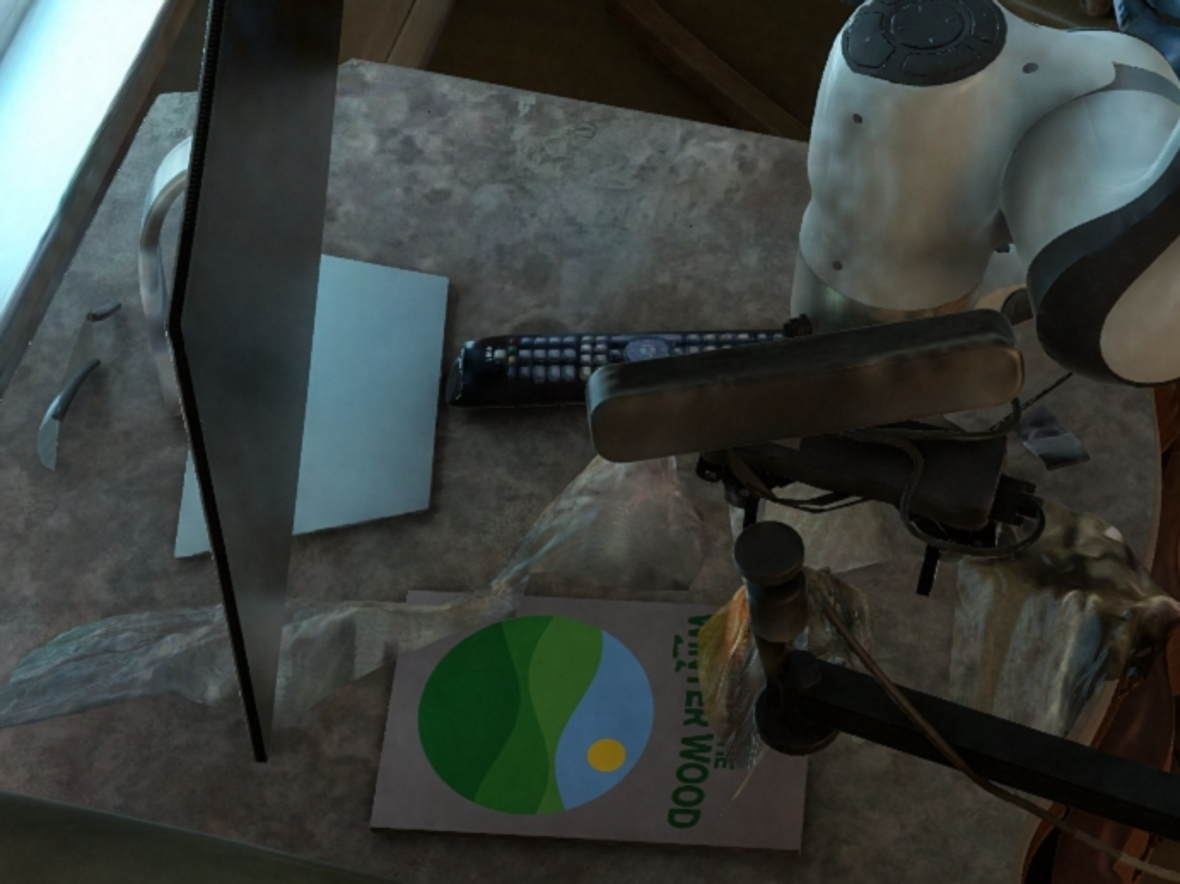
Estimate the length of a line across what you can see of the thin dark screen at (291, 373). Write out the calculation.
Physical size ≈ 16.2 cm
Edges: (162, 391), (443, 354)
Size in pixels = √((443 − 162)² + (391 − 354)²) = 283 px
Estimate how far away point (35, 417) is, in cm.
197.5
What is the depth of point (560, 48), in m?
2.879
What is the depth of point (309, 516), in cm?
192.4
